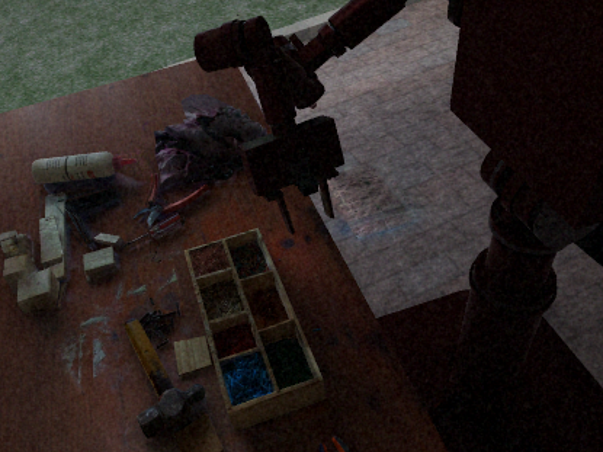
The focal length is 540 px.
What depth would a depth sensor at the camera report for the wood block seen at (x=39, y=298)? 96.6 cm
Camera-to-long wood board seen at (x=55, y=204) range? 114.5 cm
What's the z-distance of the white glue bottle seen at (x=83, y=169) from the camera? 117.2 cm
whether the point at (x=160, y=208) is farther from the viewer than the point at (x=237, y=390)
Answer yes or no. yes
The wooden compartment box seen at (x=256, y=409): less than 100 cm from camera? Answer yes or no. yes
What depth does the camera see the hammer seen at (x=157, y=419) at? 79.3 cm
